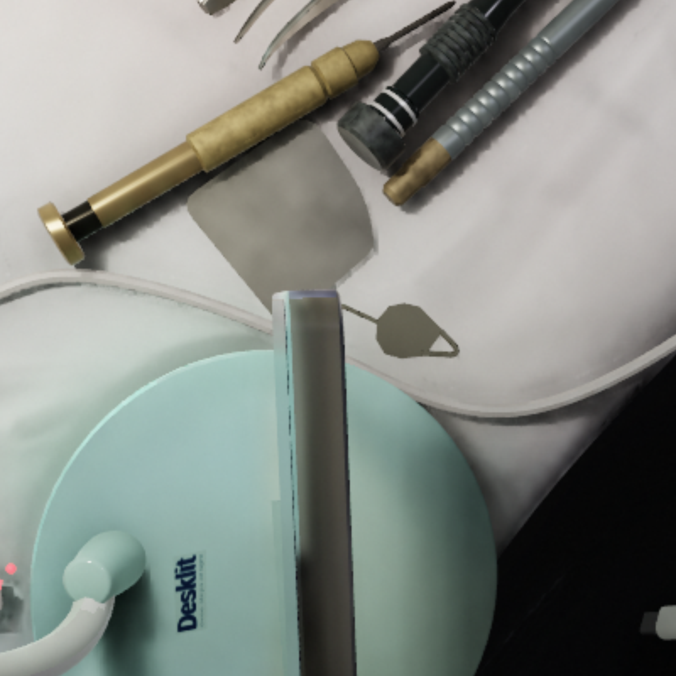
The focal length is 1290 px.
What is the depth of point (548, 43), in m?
0.323
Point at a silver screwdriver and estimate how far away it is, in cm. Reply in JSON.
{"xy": [447, 136], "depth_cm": 32.3}
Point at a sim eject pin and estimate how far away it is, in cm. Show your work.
Position in the image: (416, 335)
Edge pixels: (400, 304), (400, 357)
Span in pixels = 357 - 304 = 53 px
Actual span ≈ 1.4 cm
Depth = focal length × actual span / span in pixels = 1290 × 1.4 / 53 = 34.1 cm
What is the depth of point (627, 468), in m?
0.526
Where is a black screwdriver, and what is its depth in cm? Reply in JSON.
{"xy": [426, 78], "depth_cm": 31.7}
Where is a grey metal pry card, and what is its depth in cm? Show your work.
Position in the image: (311, 232)
Edge pixels: (243, 155), (335, 283)
Span in pixels = √((335 - 243)² + (283 - 155)²) = 158 px
Actual span ≈ 4.0 cm
Depth = focal length × actual span / span in pixels = 1290 × 4.0 / 158 = 32.7 cm
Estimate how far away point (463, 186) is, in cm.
33.3
